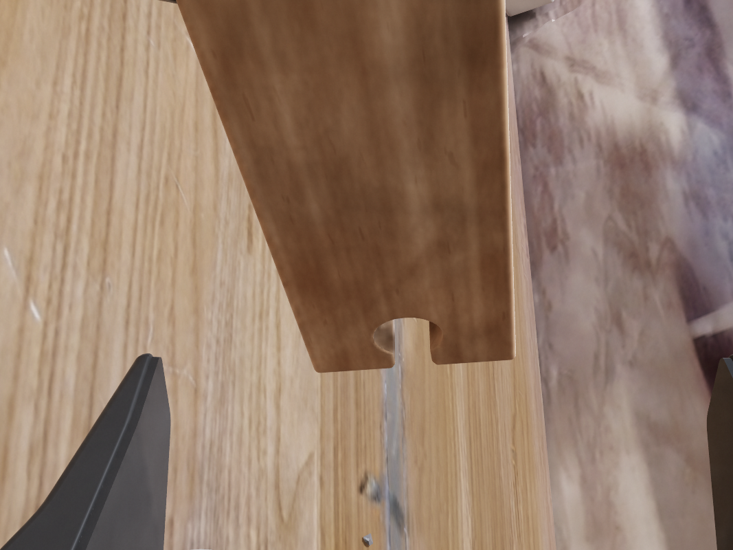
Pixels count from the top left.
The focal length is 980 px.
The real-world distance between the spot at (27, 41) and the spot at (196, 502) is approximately 16.4 cm.
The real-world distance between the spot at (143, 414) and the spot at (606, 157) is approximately 73.3 cm.
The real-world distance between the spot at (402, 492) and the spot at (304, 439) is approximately 9.6 cm.
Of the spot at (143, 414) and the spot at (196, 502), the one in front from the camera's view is the spot at (143, 414).
